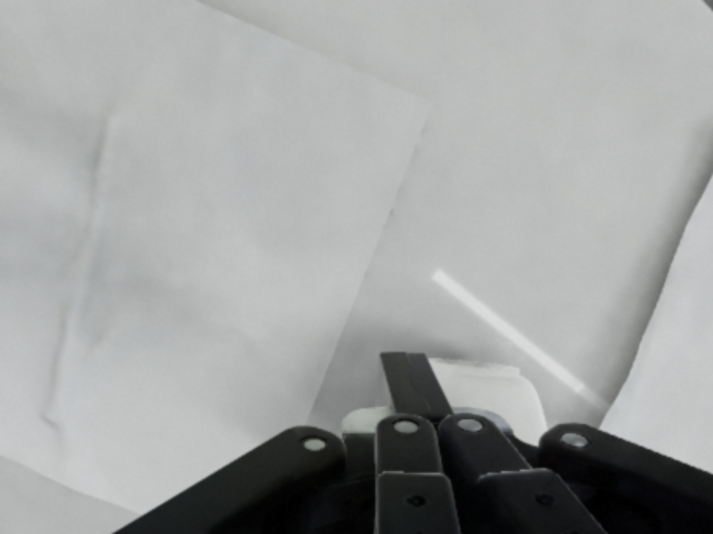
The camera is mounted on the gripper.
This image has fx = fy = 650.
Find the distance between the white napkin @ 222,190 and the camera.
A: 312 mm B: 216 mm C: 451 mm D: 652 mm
B
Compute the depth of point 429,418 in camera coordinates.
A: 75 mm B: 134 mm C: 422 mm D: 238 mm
B
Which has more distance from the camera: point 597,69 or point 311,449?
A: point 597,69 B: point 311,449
A
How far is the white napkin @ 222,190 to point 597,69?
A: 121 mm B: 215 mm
A
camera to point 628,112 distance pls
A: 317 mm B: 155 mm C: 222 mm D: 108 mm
C
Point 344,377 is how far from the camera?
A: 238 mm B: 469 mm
A
